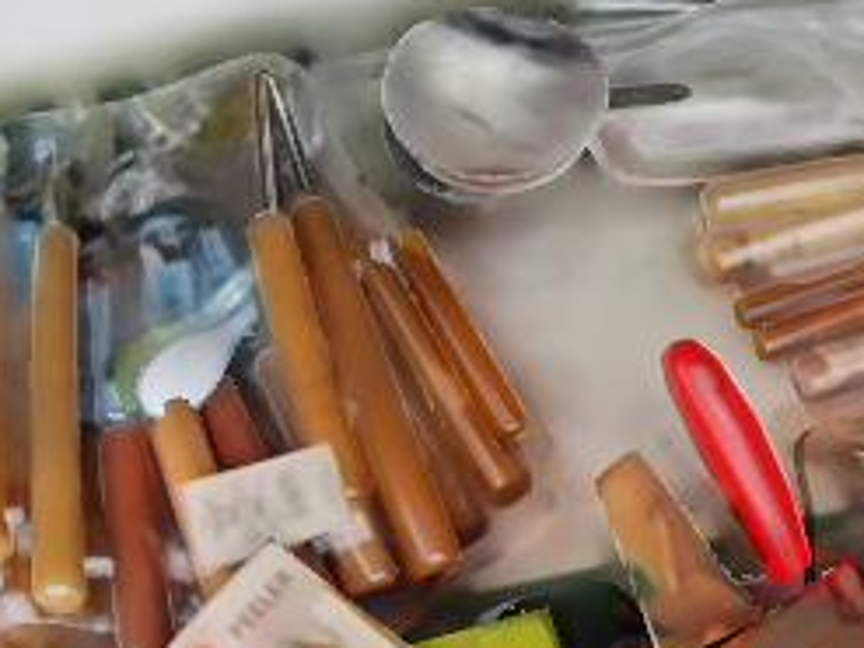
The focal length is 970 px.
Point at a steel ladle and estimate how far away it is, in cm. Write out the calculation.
Position in the image: (536, 78)
Edge pixels: (382, 99), (607, 99)
Apparent size = 607 - 382 = 225 px
Actual size ≈ 9.5 cm
Distance = focal length · actual size / apparent size = 970 · 9.5 / 225 = 41.0 cm
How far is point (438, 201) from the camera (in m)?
0.53
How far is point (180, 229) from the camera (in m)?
0.48
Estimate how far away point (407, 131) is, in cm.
40.3
